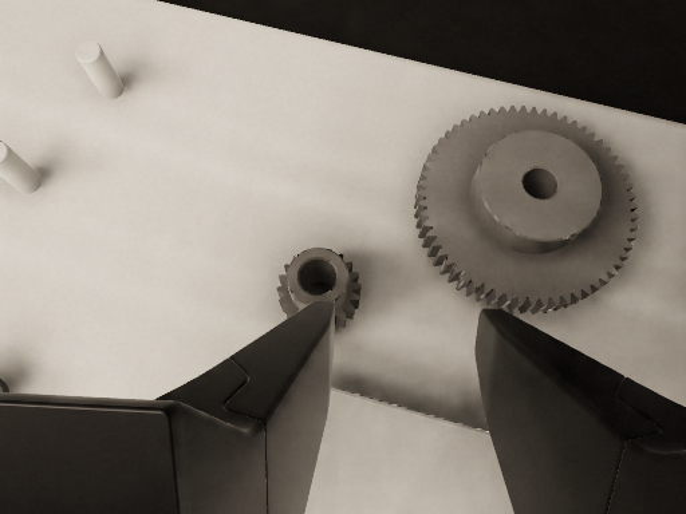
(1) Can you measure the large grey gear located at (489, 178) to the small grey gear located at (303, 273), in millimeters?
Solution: approximately 56 millimeters
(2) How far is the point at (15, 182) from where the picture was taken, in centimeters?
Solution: approximately 16.2 centimeters
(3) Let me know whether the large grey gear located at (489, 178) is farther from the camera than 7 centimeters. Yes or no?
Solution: yes
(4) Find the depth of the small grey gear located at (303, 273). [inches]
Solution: approximately 5.7 inches
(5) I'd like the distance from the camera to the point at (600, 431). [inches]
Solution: approximately 2.5 inches
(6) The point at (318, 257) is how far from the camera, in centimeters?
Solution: approximately 14.1 centimeters
